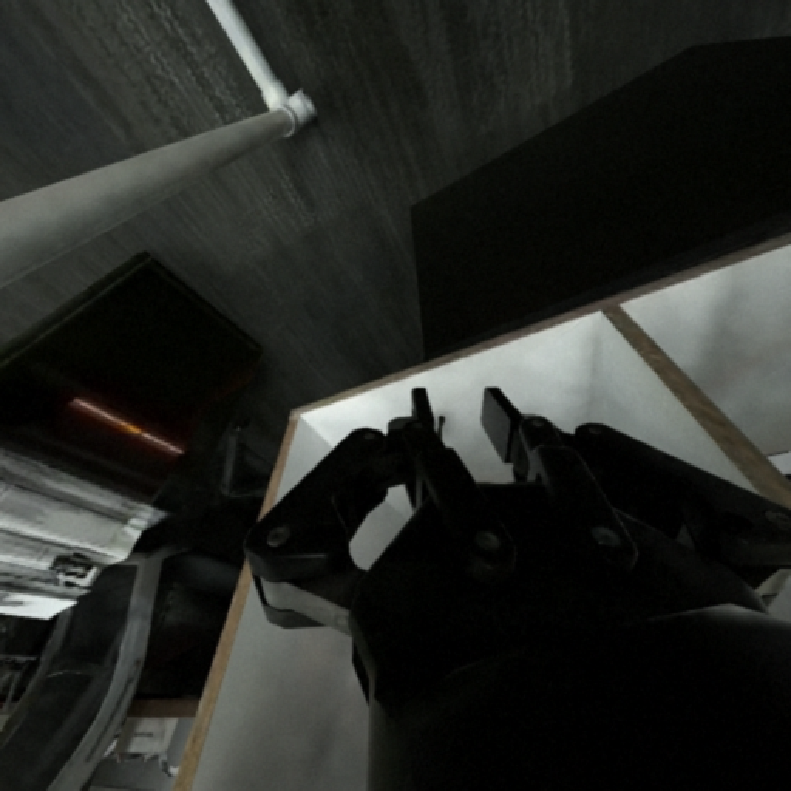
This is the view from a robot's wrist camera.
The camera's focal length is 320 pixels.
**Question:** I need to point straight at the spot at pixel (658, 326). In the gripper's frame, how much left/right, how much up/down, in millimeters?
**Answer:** Move the gripper 184 mm right and 17 mm up.

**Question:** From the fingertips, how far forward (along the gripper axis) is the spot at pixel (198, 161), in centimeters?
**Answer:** Something like 23.6 cm.

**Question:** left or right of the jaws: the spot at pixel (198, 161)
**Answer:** It's left for the spot at pixel (198, 161).

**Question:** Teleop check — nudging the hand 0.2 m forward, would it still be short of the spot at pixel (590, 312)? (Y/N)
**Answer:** N.

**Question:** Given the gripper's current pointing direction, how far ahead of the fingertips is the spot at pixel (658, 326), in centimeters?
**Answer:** Something like 10.4 cm.

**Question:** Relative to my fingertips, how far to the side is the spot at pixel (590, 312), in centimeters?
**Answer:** That's 12.5 cm right.

